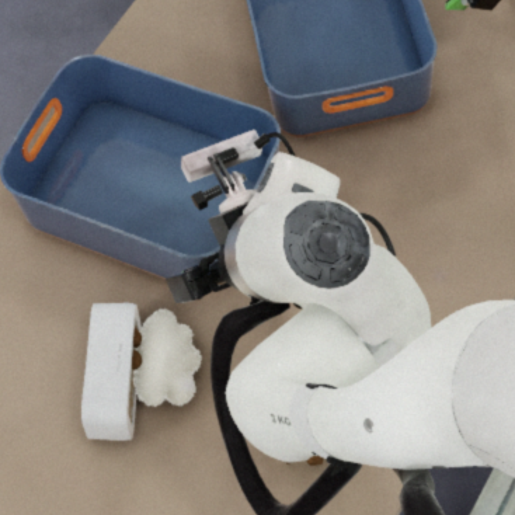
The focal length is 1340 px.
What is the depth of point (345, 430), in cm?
93.4
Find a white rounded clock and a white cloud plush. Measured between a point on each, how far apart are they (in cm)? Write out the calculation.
White rounded clock: pixel (108, 389), depth ≈ 135.3 cm
White cloud plush: pixel (156, 368), depth ≈ 138.4 cm
Offset in the image plane ≈ 4.9 cm
Depth offset = 138.4 − 135.3 = 3.1 cm
Straight-line distance = √(offset in the image plane² + depth offset²) = √(4.9² + 3.1²) = 5.8 cm
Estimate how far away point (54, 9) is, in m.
2.86
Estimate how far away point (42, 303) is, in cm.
149.4
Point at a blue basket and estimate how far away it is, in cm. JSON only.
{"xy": [312, 48], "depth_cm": 162.9}
